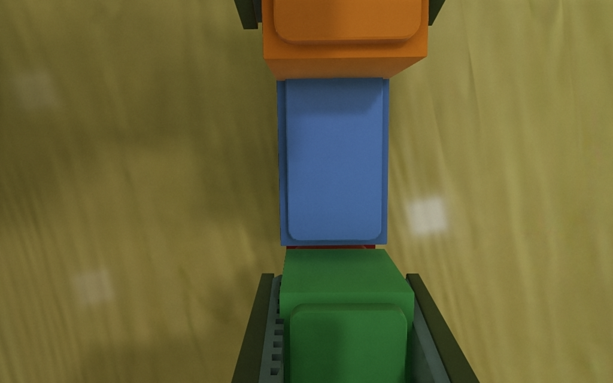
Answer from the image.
Prompt: what is distance of the point at (94, 128) to the camera
(Unit: inches) Return JSON.
Response: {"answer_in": 8.6}

Prompt: Distance of the point at (227, 297) from the lens, in inches? Return JSON.
Response: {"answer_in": 9.2}

Prompt: How far are the point at (227, 297) and the point at (458, 314) from each other, in inches? Return JSON.
Response: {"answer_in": 5.0}

Prompt: How far apart, point to point, are the point at (61, 167) and the point at (579, 278), in inches? Return JSON.
Response: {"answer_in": 11.0}

Prompt: closest to cam between the point at (307, 256) and the point at (61, 167)? Return JSON.
Response: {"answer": "point at (307, 256)"}

Prompt: Please estimate how far the point at (307, 256) lies from the point at (94, 128). (Unit: inches) Return JSON.
Response: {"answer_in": 5.8}

